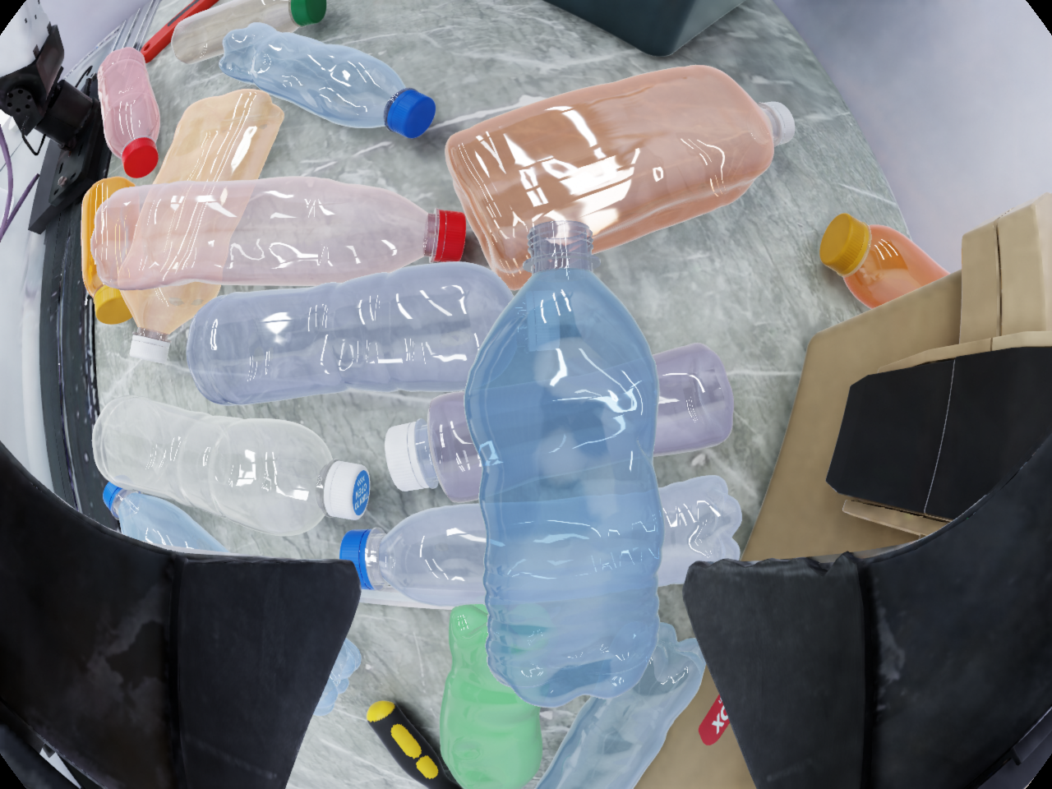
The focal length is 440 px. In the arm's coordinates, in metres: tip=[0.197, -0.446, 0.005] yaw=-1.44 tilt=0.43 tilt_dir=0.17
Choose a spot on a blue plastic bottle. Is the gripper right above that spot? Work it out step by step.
Blue plastic bottle: at (567, 542)
Where the gripper would land: (527, 507)
Gap right in the picture ≈ 0.015 m
Gap up in the picture ≈ -0.014 m
Picture right, in the arm's axes = (cos(yaw), sin(yaw)) = (cos(-1.44), sin(-1.44)) = (0.130, -0.991)
Picture up, in the arm's axes = (-sin(yaw), cos(yaw)) = (0.991, 0.130)
Move = gap right × picture right + gap up × picture up = 0.015 × (0.130, -0.991) + (-0.014) × (0.991, 0.130) = (-0.012, -0.017) m
Goal = tip + move = (0.197, -0.446) + (-0.012, -0.017) = (0.185, -0.463) m
Distance to move = √((-0.012)² + (-0.017)²) = 0.021 m
Lined up (within 0.02 m)? 0.021 ≥ 0.02, so no
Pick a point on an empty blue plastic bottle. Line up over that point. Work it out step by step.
Empty blue plastic bottle: at (272, 62)
Where the gripper would land: (527, 507)
Gap right in the picture ≈ -0.182 m
Gap up in the picture ≈ 0.281 m
Picture right, in the arm's axes = (cos(yaw), sin(yaw)) = (cos(-1.44), sin(-1.44)) = (0.130, -0.991)
Picture up, in the arm's axes = (-sin(yaw), cos(yaw)) = (0.991, 0.130)
Move = gap right × picture right + gap up × picture up = -0.182 × (0.130, -0.991) + 0.281 × (0.991, 0.130) = (0.255, 0.217) m
Goal = tip + move = (0.197, -0.446) + (0.255, 0.217) = (0.452, -0.229) m
Distance to move = √(0.255² + 0.217²) = 0.335 m
Lined up to begin with (within 0.02 m)? 0.335 ≥ 0.02, so no
